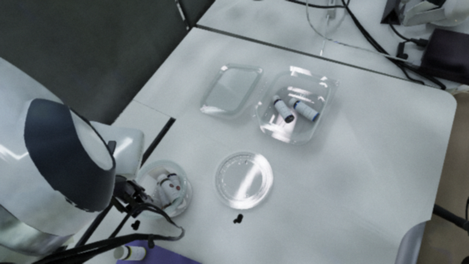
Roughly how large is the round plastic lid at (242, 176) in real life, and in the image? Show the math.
Physical size ≈ 13.2 cm
Edges: (242, 149), (242, 209)
Size in pixels = 209 - 149 = 60 px
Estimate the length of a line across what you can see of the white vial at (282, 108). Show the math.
Physical size ≈ 6.7 cm
Edges: (276, 99), (291, 122)
Size in pixels = √((291 - 276)² + (122 - 99)²) = 27 px
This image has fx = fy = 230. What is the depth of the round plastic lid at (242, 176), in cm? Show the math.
Depth = focal length · physical size / size in pixels = 230 · 13.2 / 60 = 50.6 cm
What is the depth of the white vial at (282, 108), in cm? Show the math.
Depth = focal length · physical size / size in pixels = 230 · 6.7 / 27 = 57.1 cm
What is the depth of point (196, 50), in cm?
75.4
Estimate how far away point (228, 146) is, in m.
0.57
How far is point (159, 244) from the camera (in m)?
0.49
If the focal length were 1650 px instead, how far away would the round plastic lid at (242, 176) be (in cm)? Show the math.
Depth = focal length · physical size / size in pixels = 1650 · 13.2 / 60 = 363.0 cm
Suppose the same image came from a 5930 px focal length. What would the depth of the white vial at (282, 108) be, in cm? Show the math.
Depth = focal length · physical size / size in pixels = 5930 · 6.7 / 27 = 1471.5 cm
